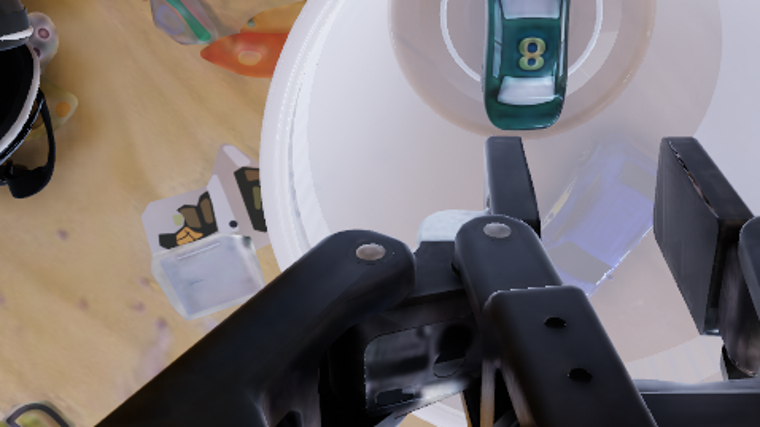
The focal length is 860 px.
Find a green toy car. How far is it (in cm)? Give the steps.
Pixel: (530, 5)
Edge pixels: (486, 11), (569, 13)
Size in pixels = sqrt((569 - 486)^2 + (13 - 11)^2) = 83 px
Physical size: about 2.5 cm
Depth = focal length * physical size / size in pixels = 860 * 2.5 / 83 = 25.9 cm
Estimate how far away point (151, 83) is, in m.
0.284
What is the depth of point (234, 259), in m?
0.308
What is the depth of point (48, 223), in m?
0.301
